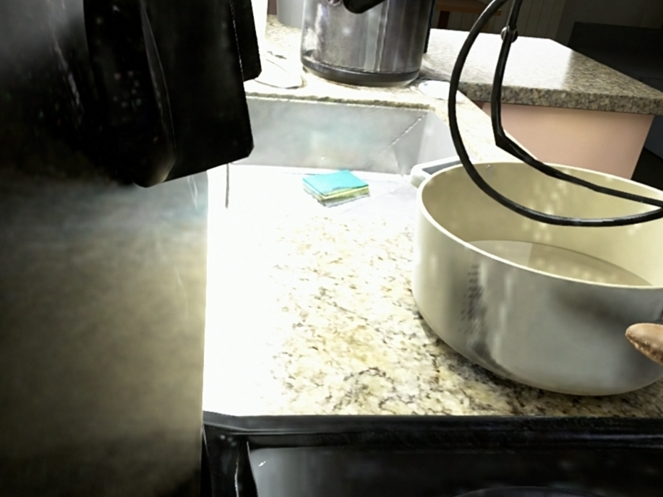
### Depth check: is the point at column 321, row 257 in front of the burner knob seen at column 145, row 93 from the camera's point of view? (Y/N)
N

### Could you check if the point at column 630, row 311 is closer to the camera than 0.9 meters? (Y/N)
Y

### Which sits closer to the camera, the point at column 387, row 78 or the point at column 238, row 36, in this frame?
the point at column 238, row 36

### Checking: how far is the point at column 509, row 426 from my camera right now? A rough figure will do.
roughly 0.38 meters

### Guess how far the point at column 275, row 300 is from the lens. A rough figure will do.
roughly 0.58 meters

### Report the depth value at the point at column 604, row 215. A rough figure will do.
roughly 0.65 meters

### Based on this photo, what's the distance between the point at column 630, row 311 and the burner knob seen at column 145, row 93? A rough figure will do.
roughly 0.42 meters

